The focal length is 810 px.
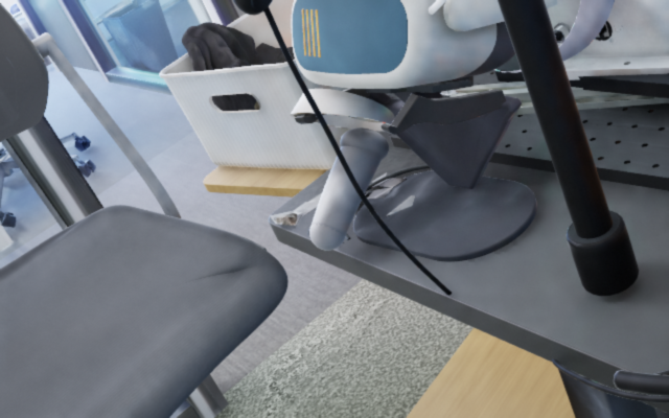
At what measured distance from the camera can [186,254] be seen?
0.84 metres

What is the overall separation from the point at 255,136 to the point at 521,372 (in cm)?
76.8

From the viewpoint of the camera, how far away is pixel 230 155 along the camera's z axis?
1.17 m

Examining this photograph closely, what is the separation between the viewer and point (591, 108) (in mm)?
751

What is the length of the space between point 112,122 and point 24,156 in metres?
0.57

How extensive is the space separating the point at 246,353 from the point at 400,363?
1.459ft

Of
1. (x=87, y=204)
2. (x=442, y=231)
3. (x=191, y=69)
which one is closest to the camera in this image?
(x=442, y=231)

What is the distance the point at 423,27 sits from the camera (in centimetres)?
57.5

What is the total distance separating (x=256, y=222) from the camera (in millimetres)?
2572

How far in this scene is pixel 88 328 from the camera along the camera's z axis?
820mm

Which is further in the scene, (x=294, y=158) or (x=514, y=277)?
(x=294, y=158)

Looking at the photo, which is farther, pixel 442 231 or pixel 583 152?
pixel 442 231

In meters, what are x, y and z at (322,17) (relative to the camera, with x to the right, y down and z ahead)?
(-0.009, -0.152, 0.642)

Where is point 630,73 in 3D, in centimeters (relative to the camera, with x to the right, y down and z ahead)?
(25.6, -11.7, 70.1)

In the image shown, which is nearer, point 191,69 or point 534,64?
point 534,64

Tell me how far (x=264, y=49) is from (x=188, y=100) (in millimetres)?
198

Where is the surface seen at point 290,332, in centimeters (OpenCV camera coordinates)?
(-10.9, 30.5, 200.0)

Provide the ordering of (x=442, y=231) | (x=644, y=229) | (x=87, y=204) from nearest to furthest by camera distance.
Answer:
(x=644, y=229), (x=442, y=231), (x=87, y=204)

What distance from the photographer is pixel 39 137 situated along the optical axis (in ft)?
4.95

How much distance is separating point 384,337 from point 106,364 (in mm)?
1135

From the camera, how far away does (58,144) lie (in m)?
1.54

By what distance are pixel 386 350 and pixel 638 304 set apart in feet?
4.23

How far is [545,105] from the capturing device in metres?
0.48
